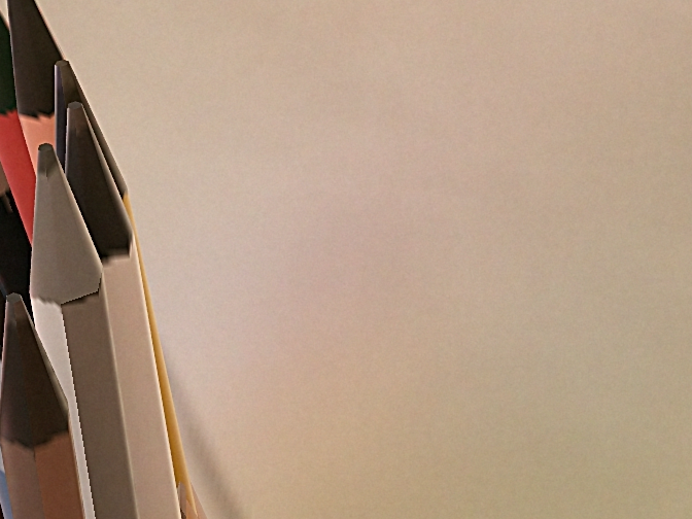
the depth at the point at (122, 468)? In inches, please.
13.1 in
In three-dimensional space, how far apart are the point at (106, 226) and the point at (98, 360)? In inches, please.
0.6 in
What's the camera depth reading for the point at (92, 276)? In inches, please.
12.5 in
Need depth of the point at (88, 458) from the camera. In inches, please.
13.0 in
